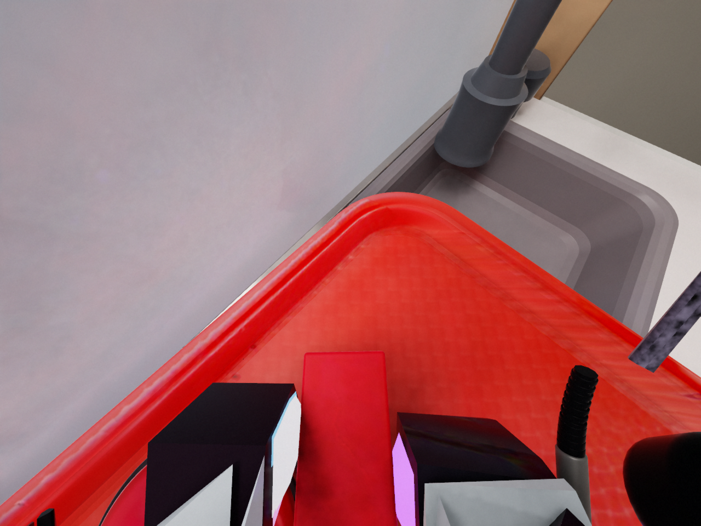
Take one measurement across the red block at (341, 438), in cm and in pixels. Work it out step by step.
True span ~ 2.4 cm
Opposite edges: (299, 438), (391, 438)
Span in pixels = 391 - 299 = 92 px
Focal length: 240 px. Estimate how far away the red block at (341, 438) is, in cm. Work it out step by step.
Distance = focal length * true span / span in pixels = 240 * 2.4 / 92 = 6.3 cm
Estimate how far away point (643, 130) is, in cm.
114.1
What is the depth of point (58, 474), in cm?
9.6
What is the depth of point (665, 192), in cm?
20.9
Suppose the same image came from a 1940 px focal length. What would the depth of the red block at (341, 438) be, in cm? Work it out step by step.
Distance = focal length * true span / span in pixels = 1940 * 2.4 / 92 = 50.6 cm
